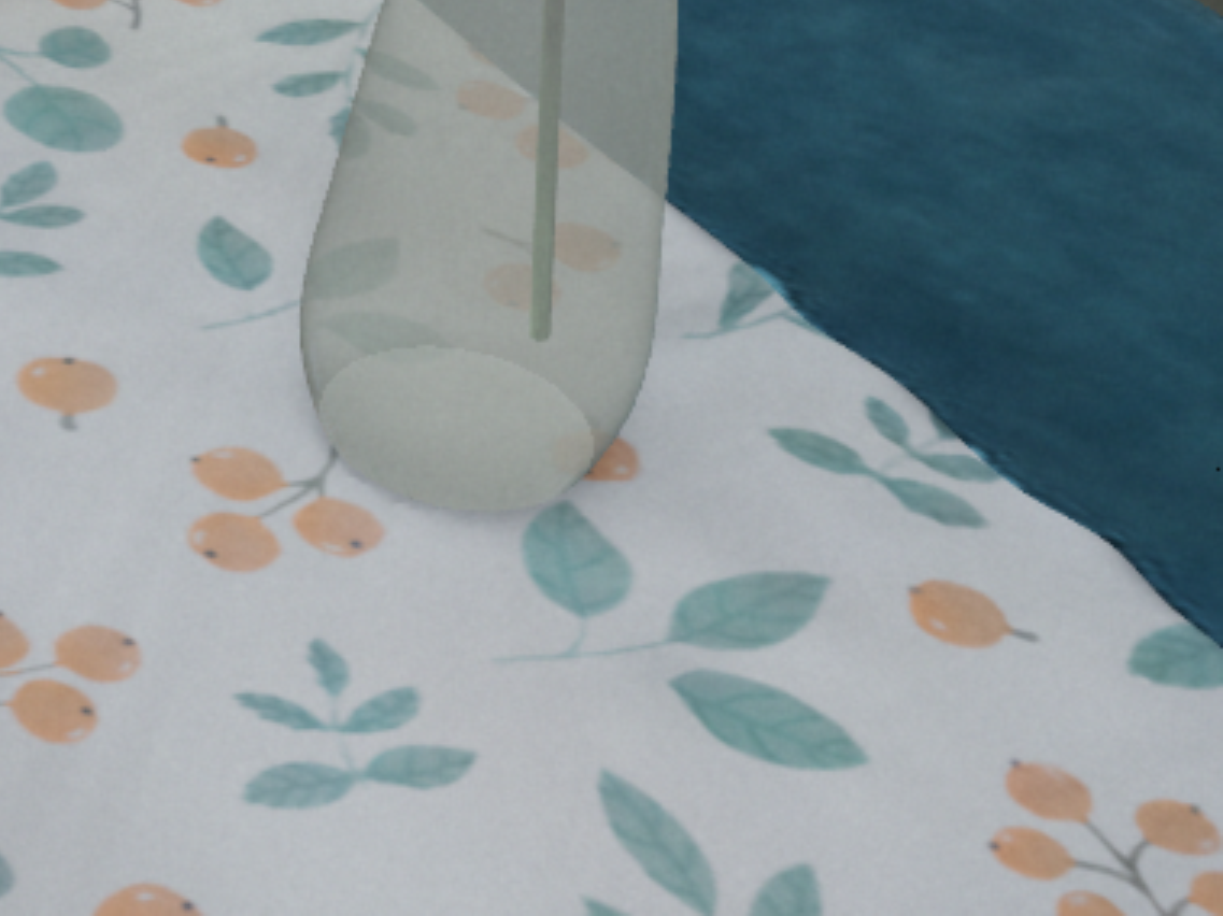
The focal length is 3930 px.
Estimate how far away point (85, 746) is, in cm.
88.8
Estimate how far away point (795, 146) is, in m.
1.16
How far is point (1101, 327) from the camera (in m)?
1.09
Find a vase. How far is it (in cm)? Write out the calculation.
Location: (495, 240)
Edges: (368, 52), (670, 121)
Size in pixels = √((670 - 368)² + (121 - 52)²) = 310 px
Real size ≈ 7.4 cm
Depth = focal length × real size / size in pixels = 3930 × 7.4 / 310 = 93.8 cm
